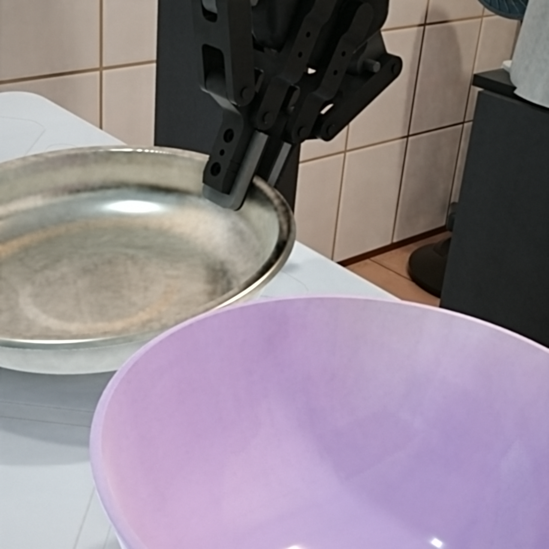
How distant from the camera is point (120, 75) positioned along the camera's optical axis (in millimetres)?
1606

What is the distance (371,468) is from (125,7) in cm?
136.4

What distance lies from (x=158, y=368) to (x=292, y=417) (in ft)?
0.18

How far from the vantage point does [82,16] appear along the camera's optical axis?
1515 mm

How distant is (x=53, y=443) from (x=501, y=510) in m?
0.15

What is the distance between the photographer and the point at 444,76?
2201 millimetres

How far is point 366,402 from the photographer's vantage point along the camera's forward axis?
1.054 feet

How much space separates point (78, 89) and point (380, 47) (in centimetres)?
116.7

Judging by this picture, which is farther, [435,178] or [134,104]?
[435,178]

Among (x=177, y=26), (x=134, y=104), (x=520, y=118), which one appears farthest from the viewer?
(x=134, y=104)

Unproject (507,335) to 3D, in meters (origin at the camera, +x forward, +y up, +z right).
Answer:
(0.305, -0.019, 0.073)

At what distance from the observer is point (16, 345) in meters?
0.33

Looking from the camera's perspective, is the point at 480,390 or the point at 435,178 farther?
the point at 435,178

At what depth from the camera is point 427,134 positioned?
2.25 meters

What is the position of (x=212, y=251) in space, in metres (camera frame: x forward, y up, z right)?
(0.441, 0.010, -0.028)

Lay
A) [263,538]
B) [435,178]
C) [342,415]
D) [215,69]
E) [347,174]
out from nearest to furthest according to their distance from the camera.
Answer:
[263,538], [342,415], [215,69], [347,174], [435,178]

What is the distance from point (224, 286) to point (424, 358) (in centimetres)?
12.2

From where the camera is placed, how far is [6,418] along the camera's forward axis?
13.94 inches

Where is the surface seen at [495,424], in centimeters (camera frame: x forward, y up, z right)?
(30.8, -4.8, 7.0)

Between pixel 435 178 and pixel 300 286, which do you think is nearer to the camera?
pixel 300 286

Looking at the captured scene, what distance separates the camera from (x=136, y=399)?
271mm

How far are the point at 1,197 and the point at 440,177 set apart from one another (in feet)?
6.49

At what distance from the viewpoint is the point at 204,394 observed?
0.982 ft
